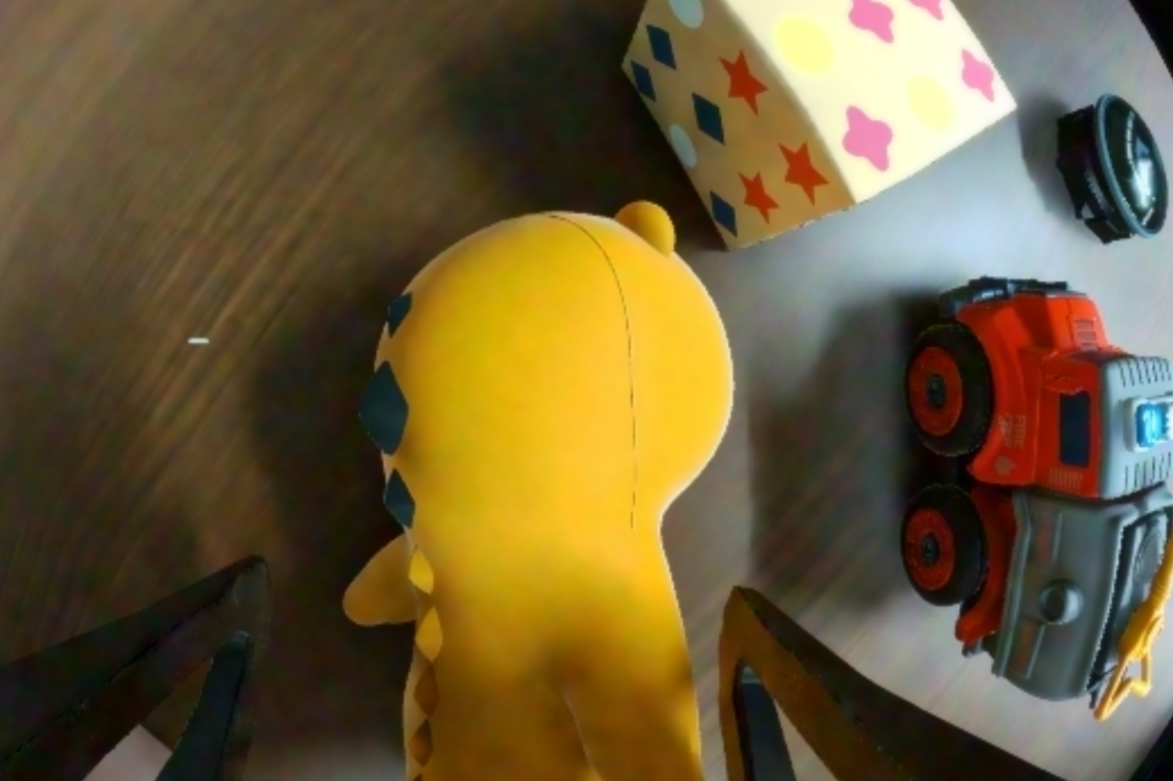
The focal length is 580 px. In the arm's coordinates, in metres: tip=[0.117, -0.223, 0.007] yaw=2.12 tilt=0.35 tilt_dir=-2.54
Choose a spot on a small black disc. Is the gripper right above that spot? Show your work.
Small black disc: pixel (1112, 155)
Where the gripper would land: (503, 548)
Gap right in the picture ≈ 0.186 m
Gap up in the picture ≈ 0.135 m
Picture right, in the arm's axes = (cos(yaw), sin(yaw)) = (cos(2.12), sin(2.12)) = (-0.522, 0.853)
Picture up, in the arm's axes = (-sin(yaw), cos(yaw)) = (-0.853, -0.522)
Move = gap right × picture right + gap up × picture up = 0.186 × (-0.522, 0.853) + 0.135 × (-0.853, -0.522) = (-0.212, 0.088) m
New position = tip + move = (0.117, -0.223) + (-0.212, 0.088) = (-0.095, -0.135) m
Distance to move = √((-0.212)² + 0.088²) = 0.230 m
Lined up (within 0.02 m)? 0.230 ≥ 0.02, so no
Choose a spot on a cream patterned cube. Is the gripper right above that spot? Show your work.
Cream patterned cube: pixel (811, 78)
Where the gripper would land: (503, 548)
Gap right in the picture ≈ 0.044 m
Gap up in the picture ≈ 0.096 m
Picture right, in the arm's axes = (cos(yaw), sin(yaw)) = (cos(2.12), sin(2.12)) = (-0.522, 0.853)
Picture up, in the arm's axes = (-sin(yaw), cos(yaw)) = (-0.853, -0.522)
Move = gap right × picture right + gap up × picture up = 0.044 × (-0.522, 0.853) + 0.096 × (-0.853, -0.522) = (-0.105, -0.013) m
New position = tip + move = (0.117, -0.223) + (-0.105, -0.013) = (0.012, -0.236) m
Distance to move = √((-0.105)² + (-0.013)²) = 0.106 m
Lined up (within 0.02 m)? 0.106 ≥ 0.02, so no
